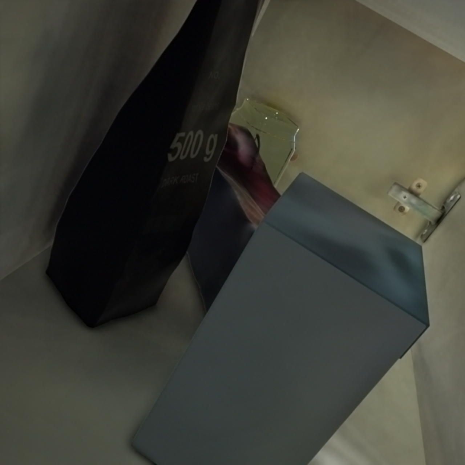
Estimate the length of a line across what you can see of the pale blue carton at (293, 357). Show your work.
Actual span ≈ 6.6 cm
Endpoints: (210, 306), (362, 400)
Span in pixels = √((362 - 210)² + (400 - 306)²) = 179 px
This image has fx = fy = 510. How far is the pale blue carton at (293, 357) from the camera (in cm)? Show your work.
Distance = focal length × actual span / span in pixels = 510 × 6.6 / 179 = 18.8 cm
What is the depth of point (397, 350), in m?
0.176
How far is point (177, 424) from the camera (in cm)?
22.0
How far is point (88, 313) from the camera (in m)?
0.279
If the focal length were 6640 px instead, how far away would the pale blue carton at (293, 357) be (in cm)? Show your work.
Distance = focal length × actual span / span in pixels = 6640 × 6.6 / 179 = 244.8 cm
